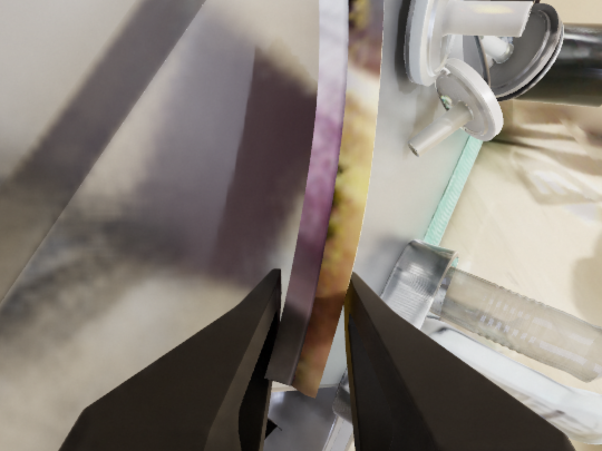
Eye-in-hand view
how far away is the clear bottle near <594, 351> from the camera in this shot
(a) 31.1 centimetres
(b) 61.6 centimetres
=> a
how far away is the disc near <457, 85> from the camera in this shot
(a) 44.4 centimetres
(b) 25.8 centimetres
=> b
how far away is the mint-green strip near <453, 194> from the camera in this shot
(a) 52.9 centimetres
(b) 110.0 centimetres
(c) 76.3 centimetres
(d) 36.7 centimetres
=> a
